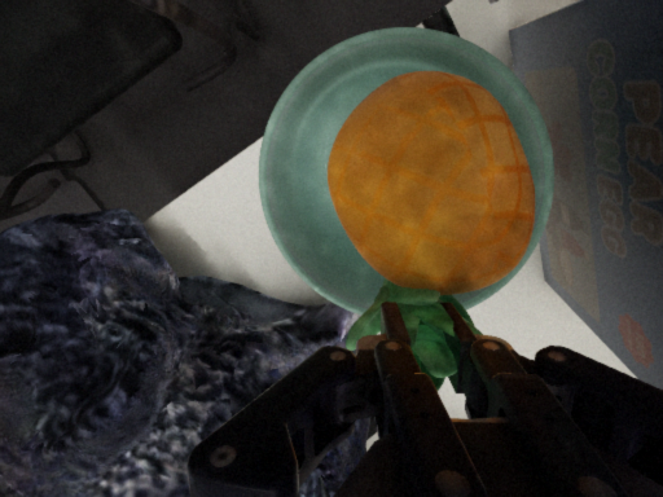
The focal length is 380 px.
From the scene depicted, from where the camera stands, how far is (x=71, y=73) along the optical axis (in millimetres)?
657

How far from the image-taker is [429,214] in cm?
13.7

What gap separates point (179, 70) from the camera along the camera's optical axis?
100.4 centimetres

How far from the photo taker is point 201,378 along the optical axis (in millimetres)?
278

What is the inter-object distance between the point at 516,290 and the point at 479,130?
236 millimetres

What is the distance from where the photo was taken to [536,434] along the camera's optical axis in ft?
0.266

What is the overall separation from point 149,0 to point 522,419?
19.75 inches

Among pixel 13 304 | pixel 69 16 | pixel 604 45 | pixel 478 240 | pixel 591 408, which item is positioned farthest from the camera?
pixel 69 16

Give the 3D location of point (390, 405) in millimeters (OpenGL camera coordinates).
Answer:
(15, -40, -97)

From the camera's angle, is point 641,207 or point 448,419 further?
point 641,207

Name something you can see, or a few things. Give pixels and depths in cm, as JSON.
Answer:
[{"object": "orange toy fruit", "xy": [394, 171], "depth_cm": 13.8}]

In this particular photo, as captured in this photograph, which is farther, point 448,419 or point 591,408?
point 591,408

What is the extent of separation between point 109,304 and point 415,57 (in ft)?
0.883

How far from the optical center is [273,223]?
0.231 meters

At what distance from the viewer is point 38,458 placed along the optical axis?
10.07 inches

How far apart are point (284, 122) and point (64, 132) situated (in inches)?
27.39

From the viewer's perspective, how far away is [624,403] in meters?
0.100

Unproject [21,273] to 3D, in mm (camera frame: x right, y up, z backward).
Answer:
(-239, -19, -295)
